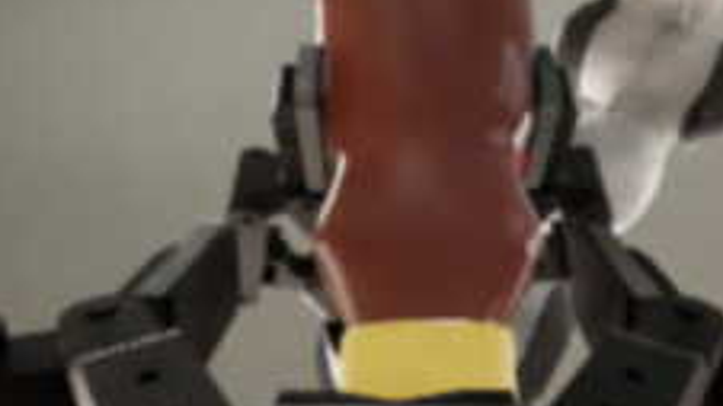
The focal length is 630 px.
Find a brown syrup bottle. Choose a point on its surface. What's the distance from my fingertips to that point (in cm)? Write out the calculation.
Where the fingertips would meet: at (407, 258), depth ≈ 15.0 cm
Brown syrup bottle: at (417, 129), depth ≈ 14.2 cm
Ahead = object depth − fingertip depth = 14.2 − 15.0 = -0.8 cm
Right of the fingertips ≈ 0.3 cm
Down from the fingertips ≈ -3.0 cm
Straight-line distance = √(ahead² + right² + down²) = √((-0.8)² + 0.3² + (-3.0)²) = 3.1 cm
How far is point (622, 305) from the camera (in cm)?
11.2
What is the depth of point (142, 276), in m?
0.122
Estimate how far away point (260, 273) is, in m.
0.207
